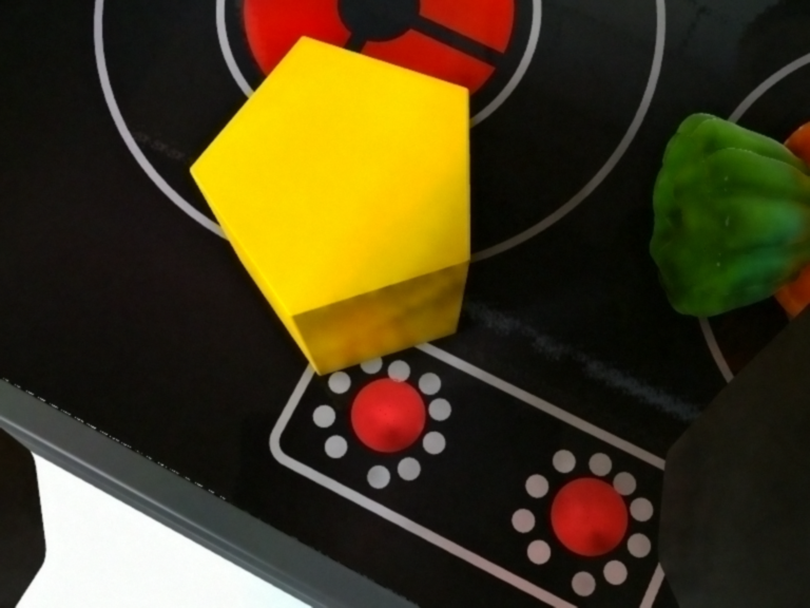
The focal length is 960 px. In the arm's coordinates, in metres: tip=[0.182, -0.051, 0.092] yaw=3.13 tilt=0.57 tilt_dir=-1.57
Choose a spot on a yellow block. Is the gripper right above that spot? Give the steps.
Yellow block: at (347, 252)
Where the gripper would land: (376, 525)
Error right in the picture ≈ -0.002 m
Error up in the picture ≈ 0.033 m
Picture right, in the arm's axes = (cos(yaw), sin(yaw)) = (cos(3.13), sin(3.13)) = (-1.000, 0.012)
Picture up, in the arm's axes = (-sin(yaw), cos(yaw)) = (-0.012, -1.000)
Move = error right · picture right + error up · picture up = -0.002 · (-1.000, 0.012) + 0.033 · (-0.012, -1.000) = (0.002, -0.033) m
Goal = tip + move = (0.182, -0.051) + (0.002, -0.033) = (0.184, -0.084) m
Distance to move = √(0.002² + (-0.033)²) = 0.033 m
Lined up (within 0.02 m)? 0.033 ≥ 0.02, so no
